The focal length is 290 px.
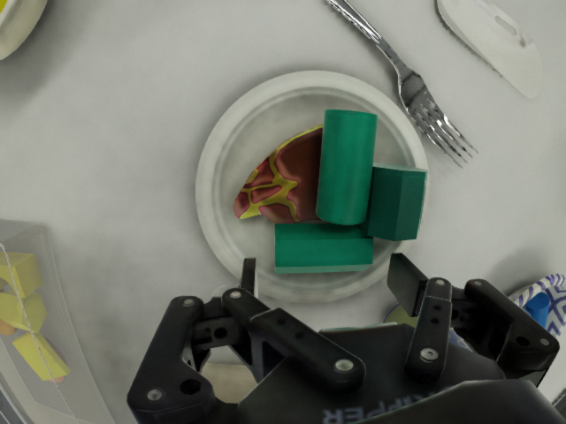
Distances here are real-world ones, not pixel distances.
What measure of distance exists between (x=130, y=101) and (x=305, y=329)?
17.9cm

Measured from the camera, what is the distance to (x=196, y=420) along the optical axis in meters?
0.062

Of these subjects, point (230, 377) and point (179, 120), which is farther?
point (230, 377)

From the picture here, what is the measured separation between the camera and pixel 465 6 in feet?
0.520

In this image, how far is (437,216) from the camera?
0.204 m

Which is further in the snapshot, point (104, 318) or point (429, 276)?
point (104, 318)

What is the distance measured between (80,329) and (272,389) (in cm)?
25.1

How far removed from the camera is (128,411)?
0.250 m

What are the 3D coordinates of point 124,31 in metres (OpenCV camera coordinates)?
(-0.111, -0.126, 0.157)

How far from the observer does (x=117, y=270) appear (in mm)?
203

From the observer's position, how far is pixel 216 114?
7.01 inches

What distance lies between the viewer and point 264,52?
16.9 centimetres

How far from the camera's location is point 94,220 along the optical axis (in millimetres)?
192

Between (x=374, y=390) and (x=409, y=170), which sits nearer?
(x=374, y=390)

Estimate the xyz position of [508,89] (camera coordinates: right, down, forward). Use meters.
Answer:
(0.188, -0.102, 0.179)

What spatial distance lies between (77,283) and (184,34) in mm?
215

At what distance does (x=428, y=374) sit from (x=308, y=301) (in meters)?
0.138
